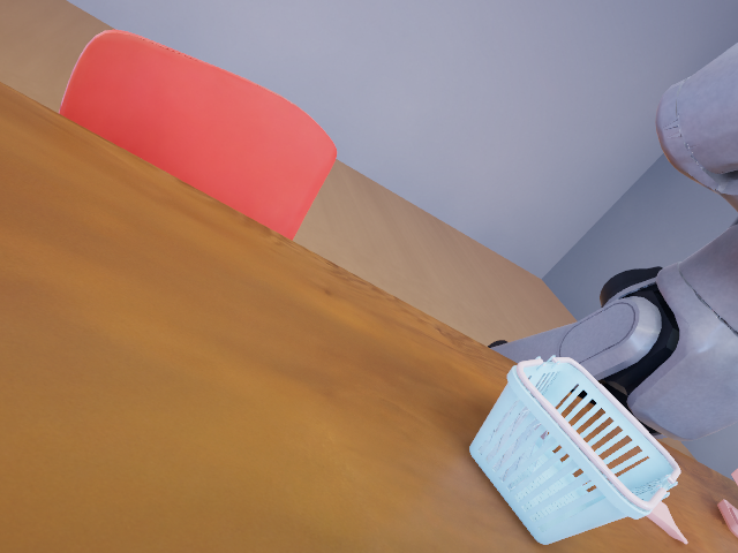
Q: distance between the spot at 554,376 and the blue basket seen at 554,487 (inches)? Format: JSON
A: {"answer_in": 4.0}
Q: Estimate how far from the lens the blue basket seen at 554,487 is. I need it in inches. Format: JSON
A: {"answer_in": 18.8}
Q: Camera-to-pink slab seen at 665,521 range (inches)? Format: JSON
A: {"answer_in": 22.2}
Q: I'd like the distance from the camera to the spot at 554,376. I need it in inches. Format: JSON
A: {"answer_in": 20.2}
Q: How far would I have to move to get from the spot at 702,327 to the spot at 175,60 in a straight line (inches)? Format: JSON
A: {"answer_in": 32.2}
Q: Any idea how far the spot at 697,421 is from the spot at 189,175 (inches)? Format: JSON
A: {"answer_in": 33.4}
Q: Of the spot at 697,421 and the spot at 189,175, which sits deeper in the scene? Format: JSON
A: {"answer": "spot at 697,421"}
